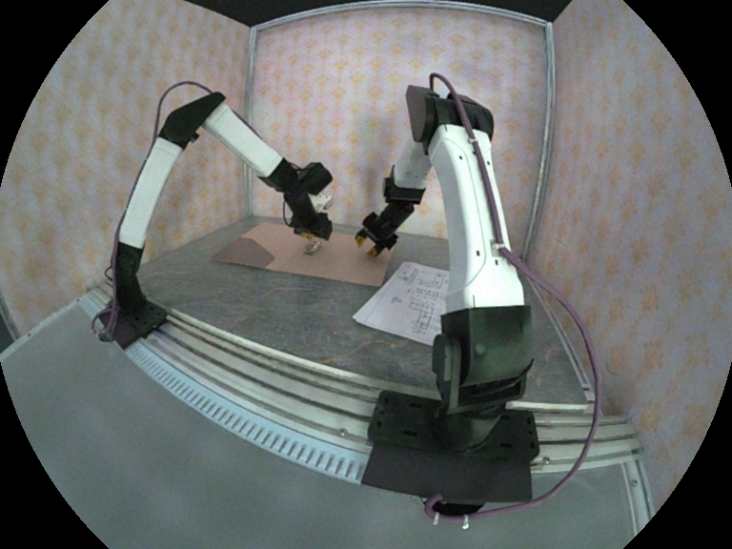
The camera is separated from the spot at [341, 329] by 43 centimetres.
Looking through the camera, the spot at [393, 422] is about 25 centimetres away.
Measured from the camera, the spot at [238, 319] is 42 centimetres away.
